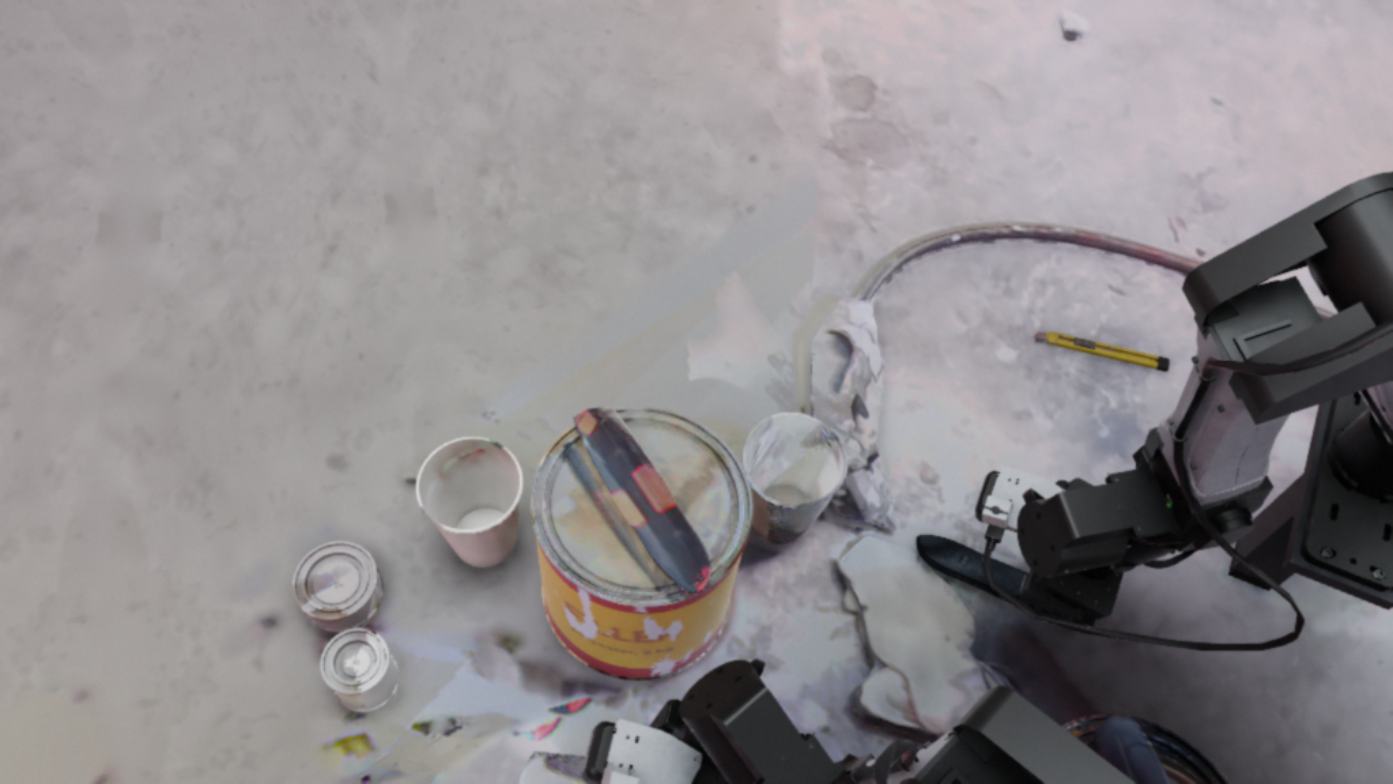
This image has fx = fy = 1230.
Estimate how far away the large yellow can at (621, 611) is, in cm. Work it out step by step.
Actual span ≈ 15.6 cm
Opposite edges: (544, 605), (726, 621)
Span in the image = sqrt((726 - 544)^2 + (621 - 605)^2) = 183 px
Distance = focal length * actual span / span in the image = 1230 * 15.6 / 183 = 104.9 cm
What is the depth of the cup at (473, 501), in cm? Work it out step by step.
Actual span ≈ 8.6 cm
Opposite edges: (439, 530), (519, 463)
Span in the image = sqrt((519 - 439)^2 + (530 - 463)^2) = 104 px
Distance = focal length * actual span / span in the image = 1230 * 8.6 / 104 = 101.7 cm
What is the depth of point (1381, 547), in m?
0.928
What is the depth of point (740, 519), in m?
0.937
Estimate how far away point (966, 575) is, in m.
1.132
